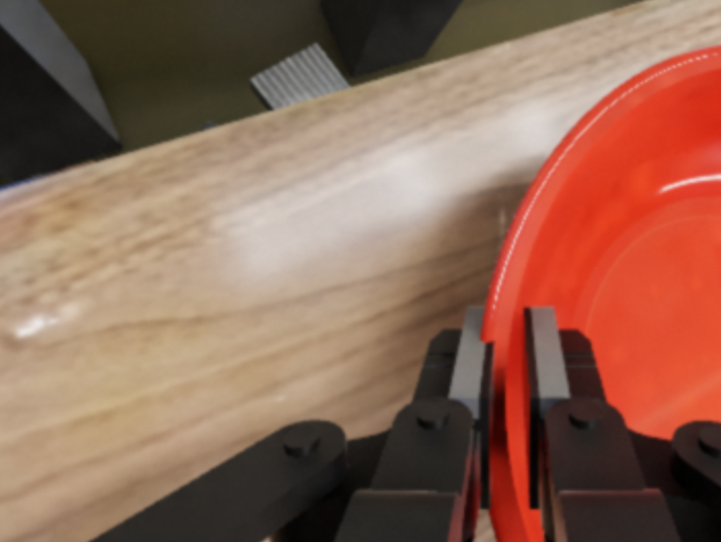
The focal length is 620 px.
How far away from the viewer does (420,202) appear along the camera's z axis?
19.0cm

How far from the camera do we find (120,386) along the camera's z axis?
17.9 cm

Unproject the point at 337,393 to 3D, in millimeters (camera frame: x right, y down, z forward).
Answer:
(-3, 33, 186)

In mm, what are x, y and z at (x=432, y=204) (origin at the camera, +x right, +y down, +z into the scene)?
(24, -21, 191)

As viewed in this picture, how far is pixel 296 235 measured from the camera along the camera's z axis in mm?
185

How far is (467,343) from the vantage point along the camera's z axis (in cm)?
11.8

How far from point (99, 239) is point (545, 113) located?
0.134 metres

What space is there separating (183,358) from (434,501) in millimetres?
119

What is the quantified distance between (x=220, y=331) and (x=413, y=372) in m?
0.054

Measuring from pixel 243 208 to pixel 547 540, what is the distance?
4.77 inches

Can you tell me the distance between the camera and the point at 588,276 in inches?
6.30

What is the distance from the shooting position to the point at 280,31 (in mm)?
1057

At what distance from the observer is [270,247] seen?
18.4 centimetres

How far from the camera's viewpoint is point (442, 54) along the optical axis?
43.00 inches

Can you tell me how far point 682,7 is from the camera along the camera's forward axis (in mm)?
205

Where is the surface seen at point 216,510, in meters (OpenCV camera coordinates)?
(-0.016, 0.029, 0.087)
